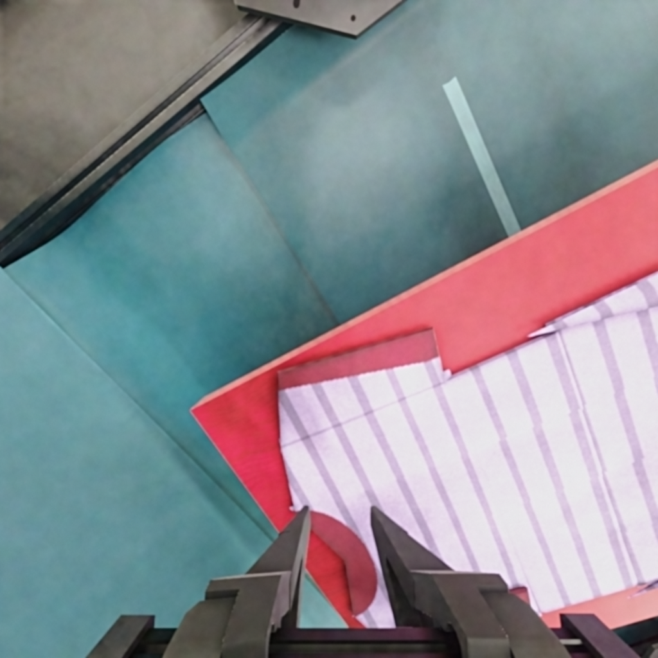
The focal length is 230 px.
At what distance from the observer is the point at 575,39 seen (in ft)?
0.61

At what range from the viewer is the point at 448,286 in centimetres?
15.0

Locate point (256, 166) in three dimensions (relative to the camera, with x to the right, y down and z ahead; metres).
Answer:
(-0.067, -0.151, 0.211)

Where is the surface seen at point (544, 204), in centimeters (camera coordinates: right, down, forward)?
(20.1, -11.6, 21.1)

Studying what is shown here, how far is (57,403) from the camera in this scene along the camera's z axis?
0.663 ft

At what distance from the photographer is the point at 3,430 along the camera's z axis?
17.0 centimetres

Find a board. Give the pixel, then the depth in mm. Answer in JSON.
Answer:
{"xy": [470, 300], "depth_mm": 151}

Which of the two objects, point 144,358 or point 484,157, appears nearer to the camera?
point 484,157

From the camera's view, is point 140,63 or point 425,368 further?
point 140,63

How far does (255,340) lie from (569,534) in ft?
1.05

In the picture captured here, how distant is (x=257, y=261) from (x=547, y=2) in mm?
317

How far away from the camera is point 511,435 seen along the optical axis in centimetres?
16.6

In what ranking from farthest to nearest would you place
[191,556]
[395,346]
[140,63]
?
[191,556]
[140,63]
[395,346]

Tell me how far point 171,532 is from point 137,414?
4.84 inches

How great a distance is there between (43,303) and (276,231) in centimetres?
25.1

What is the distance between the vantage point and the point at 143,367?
25.5 centimetres

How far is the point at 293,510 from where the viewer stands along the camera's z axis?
0.19 m

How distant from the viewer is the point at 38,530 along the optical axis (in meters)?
0.16
